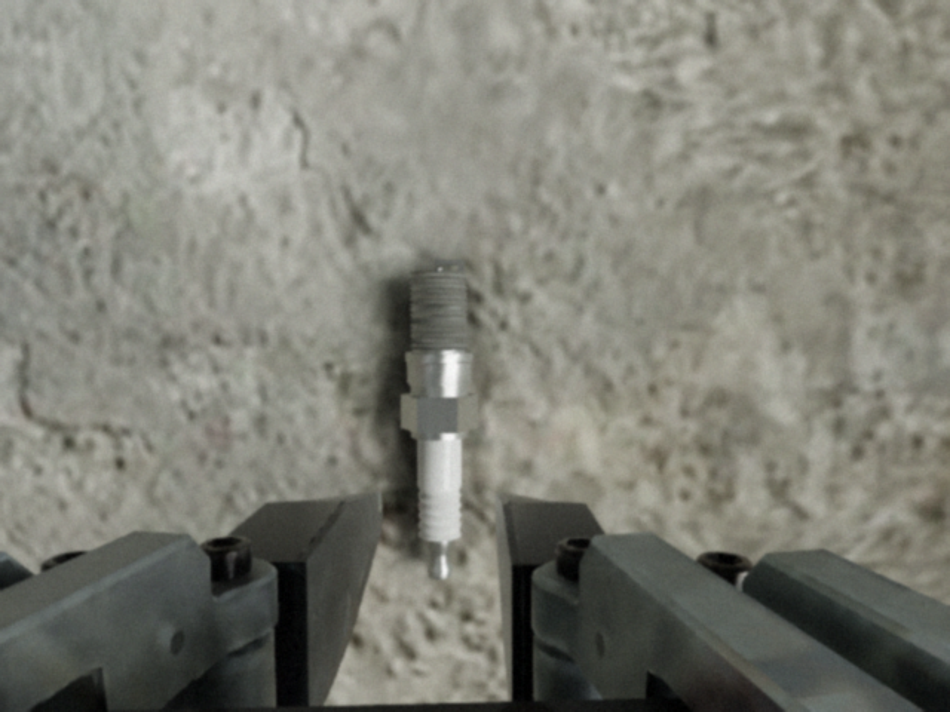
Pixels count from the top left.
- Relative distance to fingertips: is the spot at pixel 555,291 or the spark plug at 447,401 closer? Tell me briefly.
- Nearer: the spark plug at 447,401
- Would lining up on the spot at pixel 25,433 mean heading right?
- No.
- What move in the gripper's own frame would carry the fingertips to the spot at pixel 725,386? Tell me briefly.
- The fingertips need to go 7 centimetres right, 2 centimetres up and 4 centimetres forward.
